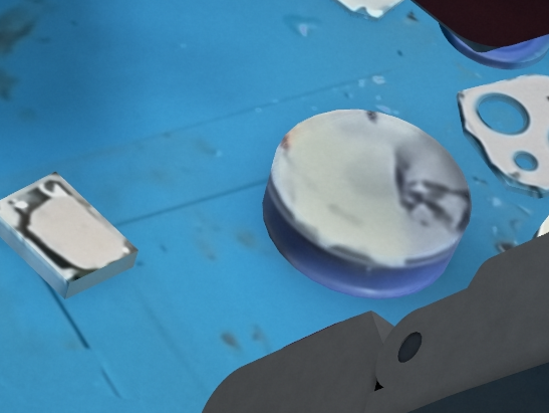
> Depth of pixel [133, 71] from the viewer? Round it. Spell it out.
sixty-seven centimetres
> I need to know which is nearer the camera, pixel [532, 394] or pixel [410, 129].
pixel [532, 394]
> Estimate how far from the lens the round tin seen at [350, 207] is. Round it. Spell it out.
sixty-three centimetres
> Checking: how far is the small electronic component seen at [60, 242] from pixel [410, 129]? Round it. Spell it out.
nine centimetres
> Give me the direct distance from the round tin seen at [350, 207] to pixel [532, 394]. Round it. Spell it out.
nineteen centimetres
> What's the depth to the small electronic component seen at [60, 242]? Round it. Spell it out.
sixty-two centimetres
